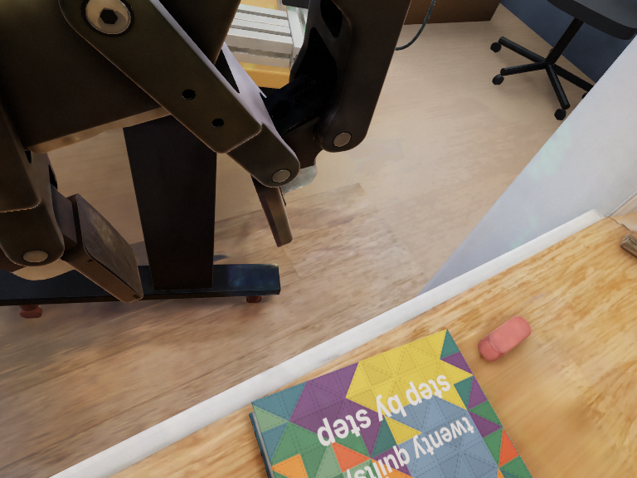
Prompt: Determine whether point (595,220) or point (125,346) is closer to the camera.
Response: That would be point (595,220).

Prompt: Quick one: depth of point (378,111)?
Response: 1.784 m, roughly.

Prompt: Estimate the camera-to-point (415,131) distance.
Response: Maybe 1.760 m.

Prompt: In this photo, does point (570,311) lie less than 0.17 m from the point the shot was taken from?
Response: no

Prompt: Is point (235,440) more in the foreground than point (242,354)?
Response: yes

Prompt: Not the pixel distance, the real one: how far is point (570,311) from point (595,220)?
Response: roughly 0.175 m

